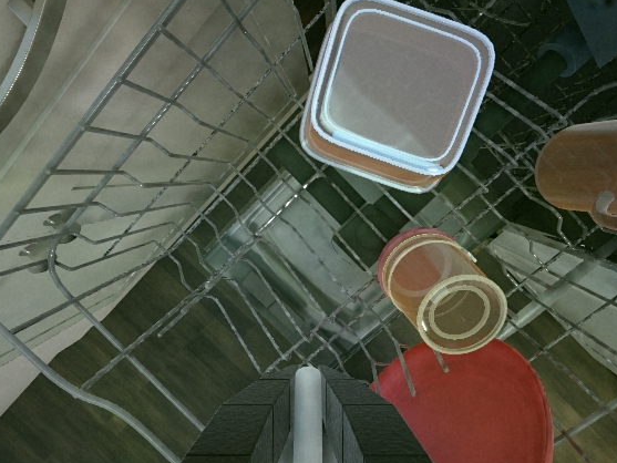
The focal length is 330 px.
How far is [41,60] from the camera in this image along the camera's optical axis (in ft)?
0.635

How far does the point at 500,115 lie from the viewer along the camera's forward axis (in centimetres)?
31.7

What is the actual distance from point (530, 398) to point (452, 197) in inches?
16.86

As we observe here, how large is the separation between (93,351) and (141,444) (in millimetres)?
377

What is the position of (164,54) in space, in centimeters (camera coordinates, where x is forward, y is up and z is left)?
(30.6, 16.2, 13.2)

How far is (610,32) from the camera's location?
0.245 m

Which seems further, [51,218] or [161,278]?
[161,278]

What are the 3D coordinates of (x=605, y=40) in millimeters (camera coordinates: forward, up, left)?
(253, 146, -227)

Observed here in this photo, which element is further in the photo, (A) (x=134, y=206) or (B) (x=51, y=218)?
(A) (x=134, y=206)

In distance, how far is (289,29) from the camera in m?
0.465

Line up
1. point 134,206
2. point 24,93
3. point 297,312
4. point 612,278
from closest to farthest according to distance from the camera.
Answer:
point 24,93
point 612,278
point 134,206
point 297,312

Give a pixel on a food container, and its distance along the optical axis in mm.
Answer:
(384,92), 210 mm

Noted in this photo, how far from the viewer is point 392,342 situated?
100.1cm

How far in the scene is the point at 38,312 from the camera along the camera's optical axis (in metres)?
0.566

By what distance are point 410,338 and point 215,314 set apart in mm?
608

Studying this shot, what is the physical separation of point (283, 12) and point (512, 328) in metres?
0.461

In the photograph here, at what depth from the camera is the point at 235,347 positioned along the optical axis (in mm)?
1051

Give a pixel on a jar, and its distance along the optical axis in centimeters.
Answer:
(443, 297), 22.6 centimeters

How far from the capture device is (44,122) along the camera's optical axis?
25.9 centimetres
